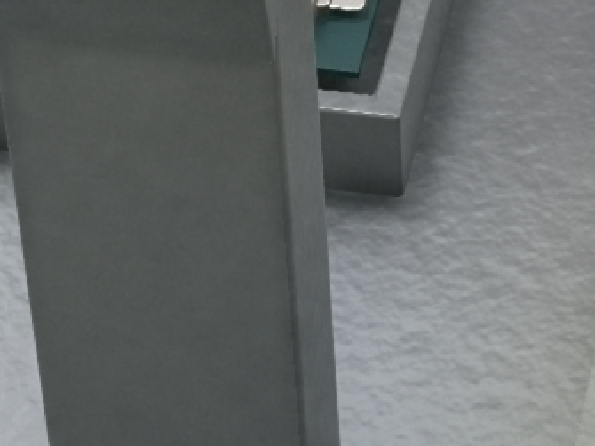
Depth of the surface at (354, 86) from the viewer?
=> It's about 49.8cm away.
Is the surface at (283, 436) further away from the camera than the surface at (2, 183)?
=> no
What is the depth value of the surface at (336, 93)?
=> That's 49.2cm.
Straight-line distance, the surface at (2, 183) to the surface at (48, 217)?
=> About 12.2cm apart.
So how far is the surface at (0, 406) from the surface at (0, 244)?
=> Straight line: 2.4cm.
Can you measure the surface at (283, 436) to the surface at (354, 86)?
=> I'd say 10.8cm.
how about the surface at (48, 217), is it farther than 20cm from the camera
=> yes
